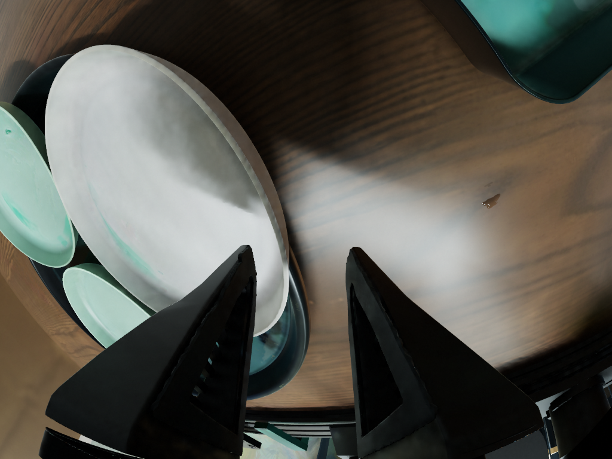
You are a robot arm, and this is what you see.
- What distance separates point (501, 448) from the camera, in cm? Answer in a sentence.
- Point (501, 448) sits 59.6 cm from the camera.
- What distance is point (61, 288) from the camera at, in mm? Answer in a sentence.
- The camera is separated from point (61, 288) by 260 mm.
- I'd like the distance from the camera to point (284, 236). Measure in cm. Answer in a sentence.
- The z-distance from the camera to point (284, 236) is 9.9 cm.
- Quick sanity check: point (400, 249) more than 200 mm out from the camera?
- no
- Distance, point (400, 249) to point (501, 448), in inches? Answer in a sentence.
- From point (400, 249) to point (501, 448) it is 44.8 in.
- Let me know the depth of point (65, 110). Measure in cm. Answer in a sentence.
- The range from the camera to point (65, 110) is 10.8 cm.
